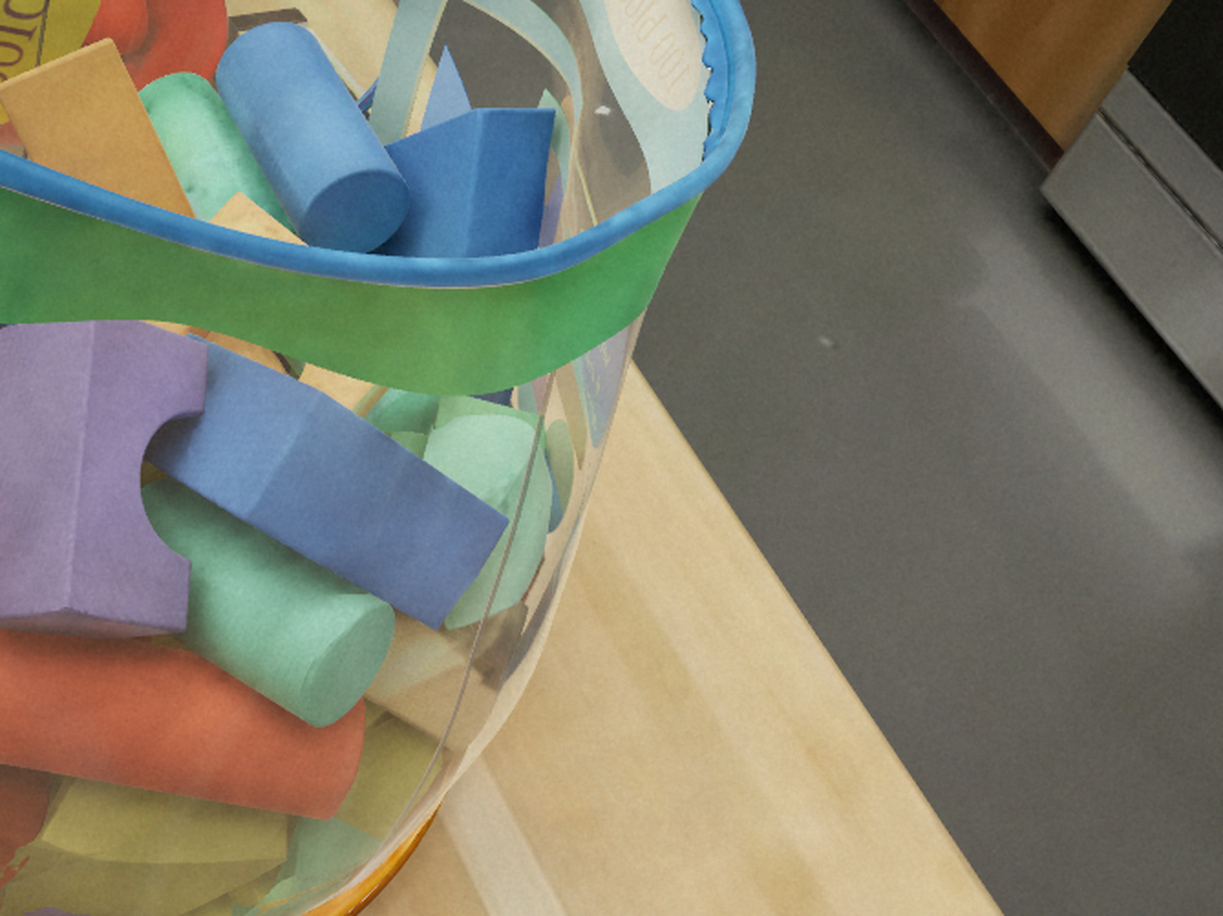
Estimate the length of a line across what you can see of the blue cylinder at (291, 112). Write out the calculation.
Physical span: about 8.4 cm
Endpoints: (243, 34), (376, 248)
Apparent span = sqrt((376 - 243)^2 + (248 - 34)^2) = 252 px
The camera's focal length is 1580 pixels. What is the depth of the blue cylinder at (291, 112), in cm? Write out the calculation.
Depth = focal length * physical span / apparent span = 1580 * 8.4 / 252 = 52.7 cm
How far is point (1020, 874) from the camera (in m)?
2.007
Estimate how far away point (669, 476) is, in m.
0.727
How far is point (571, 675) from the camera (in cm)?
63.3
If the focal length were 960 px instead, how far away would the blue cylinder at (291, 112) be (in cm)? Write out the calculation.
Depth = focal length * physical span / apparent span = 960 * 8.4 / 252 = 32.0 cm
